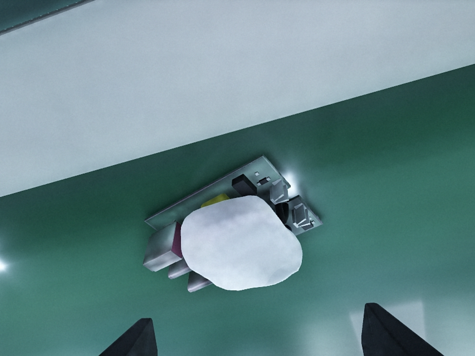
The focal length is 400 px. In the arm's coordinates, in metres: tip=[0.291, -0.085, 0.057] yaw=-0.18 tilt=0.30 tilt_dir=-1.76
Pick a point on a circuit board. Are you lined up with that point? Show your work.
Circuit board: at (243, 204)
Spot straight below the gripper: (257, 269)
Offset right in the picture ~ -0.004 m
Offset up in the picture ~ 0.020 m
Picture right, in the arm's axes = (cos(yaw), sin(yaw)) = (cos(-0.18), sin(-0.18)) = (0.984, -0.179)
Picture up, in the arm's axes = (-sin(yaw), cos(yaw)) = (0.179, 0.984)
Move = offset right * picture right + offset up * picture up = -0.004 * (0.984, -0.179) + 0.020 * (0.179, 0.984) = (0.000, 0.020) m
Goal = tip + move = (0.291, -0.085) + (0.000, 0.020) = (0.291, -0.065) m
Length of the move = sqrt(0.000**2 + 0.020**2) = 0.02000 m
Lined up (within 0.02 m)? 0.02000 >= 0.02, so no
